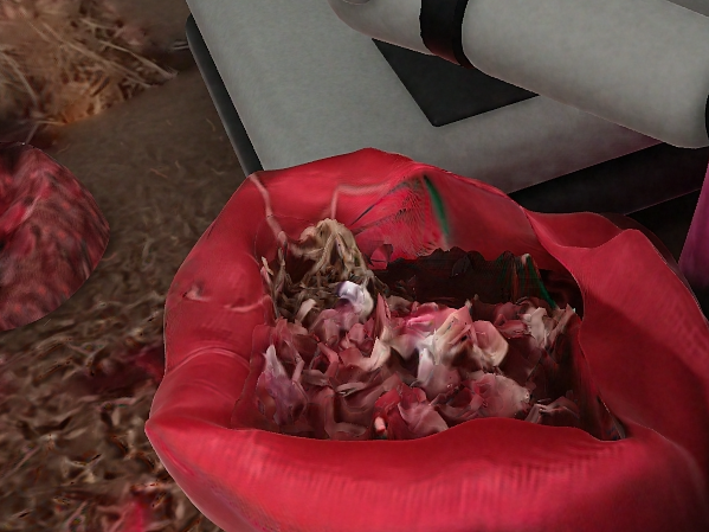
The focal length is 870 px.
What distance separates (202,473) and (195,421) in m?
0.028

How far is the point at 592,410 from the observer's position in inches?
19.77

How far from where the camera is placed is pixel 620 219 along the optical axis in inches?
25.55

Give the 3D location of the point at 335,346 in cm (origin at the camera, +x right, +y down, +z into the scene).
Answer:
(-1.2, 5.0, 54.5)

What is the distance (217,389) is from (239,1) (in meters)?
0.521

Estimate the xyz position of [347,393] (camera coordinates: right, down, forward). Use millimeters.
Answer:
(-4, 77, 527)

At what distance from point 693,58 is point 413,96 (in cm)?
42.4

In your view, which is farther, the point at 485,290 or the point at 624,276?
the point at 485,290

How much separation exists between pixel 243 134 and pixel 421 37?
487mm

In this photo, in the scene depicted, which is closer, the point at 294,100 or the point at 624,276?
the point at 624,276

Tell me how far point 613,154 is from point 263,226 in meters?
0.353

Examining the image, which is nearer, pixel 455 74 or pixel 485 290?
pixel 485 290

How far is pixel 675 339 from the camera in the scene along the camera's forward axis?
0.478 meters

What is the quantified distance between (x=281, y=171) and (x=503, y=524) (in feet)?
1.025

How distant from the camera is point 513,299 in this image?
24.31 inches

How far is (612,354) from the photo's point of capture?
492 millimetres

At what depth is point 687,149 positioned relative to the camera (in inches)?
32.33

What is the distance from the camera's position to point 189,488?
1.537 ft

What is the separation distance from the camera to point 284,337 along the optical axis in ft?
1.743

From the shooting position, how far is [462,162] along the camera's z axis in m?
0.730

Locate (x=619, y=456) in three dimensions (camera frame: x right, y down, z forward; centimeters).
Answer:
(11.9, 8.6, 39.4)

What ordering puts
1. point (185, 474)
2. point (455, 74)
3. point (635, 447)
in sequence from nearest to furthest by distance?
point (635, 447) → point (185, 474) → point (455, 74)

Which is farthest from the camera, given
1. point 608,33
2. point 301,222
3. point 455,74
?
point 455,74
